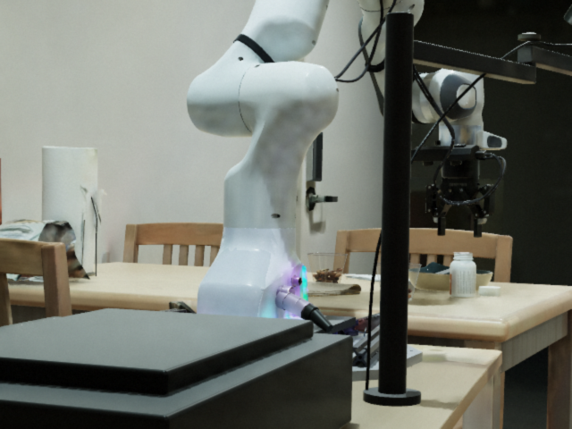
**With the gripper opened to 0.31 feet, will the white pill bottle seen at x=463, y=276 fit between the fingers?
1: No 2: Yes**
2

**Length of the white pill bottle seen at x=463, y=276 (longest side)?
1: 0.2 feet 2: 0.1 feet 3: 0.3 feet**
3

**How far is the clear cup seen at x=331, y=266 located from the white pill bottle seen at x=463, y=276?
1: 1.0 feet 2: 0.6 feet**
1

